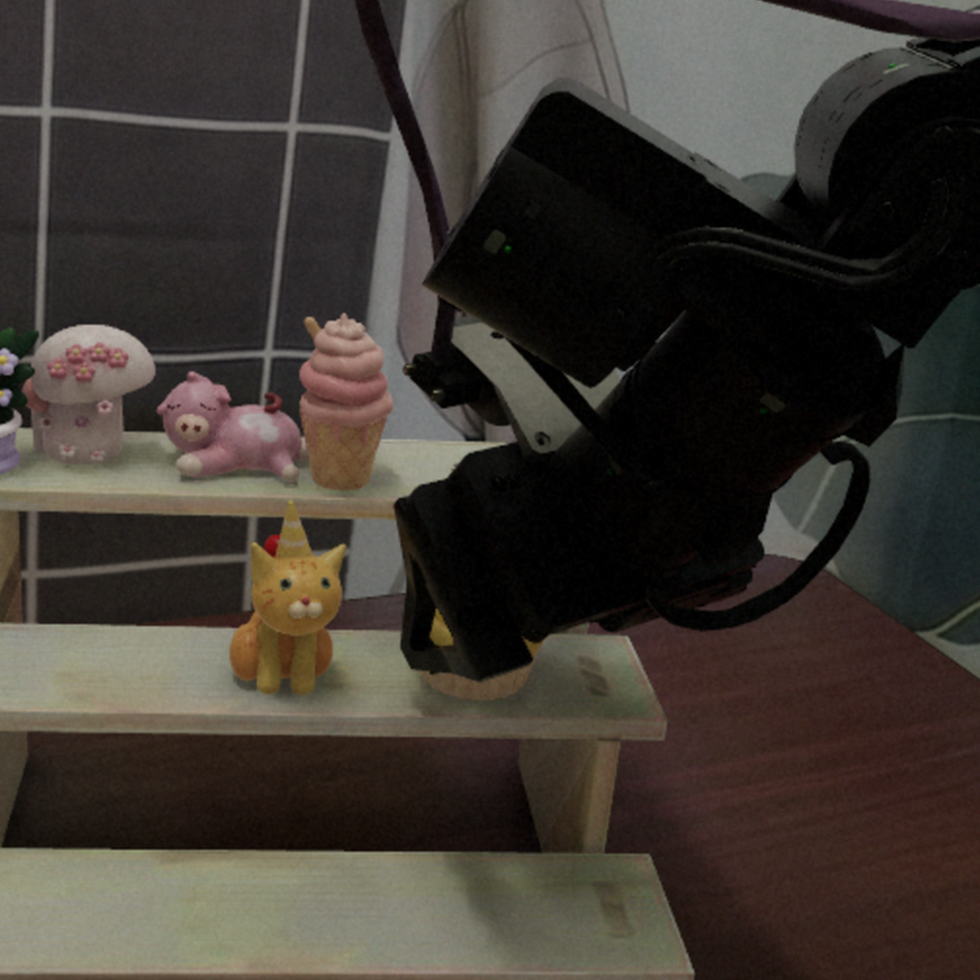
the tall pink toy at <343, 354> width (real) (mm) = 37
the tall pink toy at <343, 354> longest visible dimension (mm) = 72
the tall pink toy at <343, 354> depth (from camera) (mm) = 546
